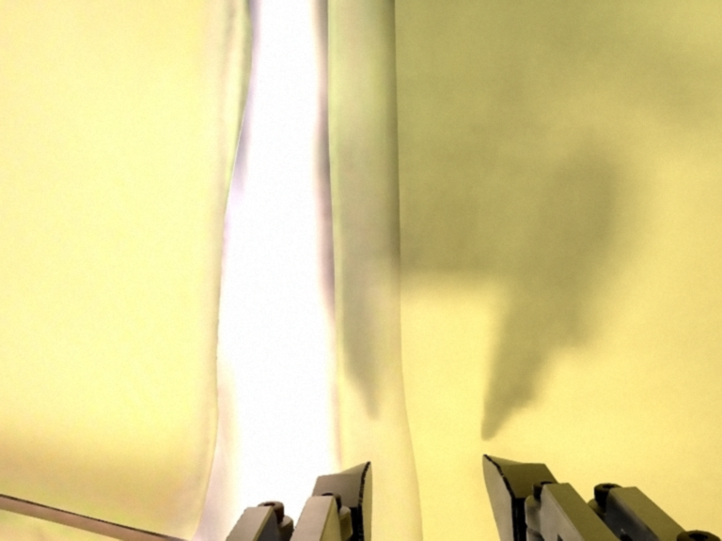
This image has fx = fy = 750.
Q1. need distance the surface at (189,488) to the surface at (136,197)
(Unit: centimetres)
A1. 11.4

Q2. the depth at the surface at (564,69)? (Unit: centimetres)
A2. 19.2

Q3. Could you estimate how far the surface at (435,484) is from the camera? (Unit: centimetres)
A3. 25.3

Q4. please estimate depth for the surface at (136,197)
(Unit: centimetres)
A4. 22.9

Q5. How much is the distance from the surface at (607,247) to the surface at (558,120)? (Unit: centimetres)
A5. 3.9

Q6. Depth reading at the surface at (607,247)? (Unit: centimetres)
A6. 20.9

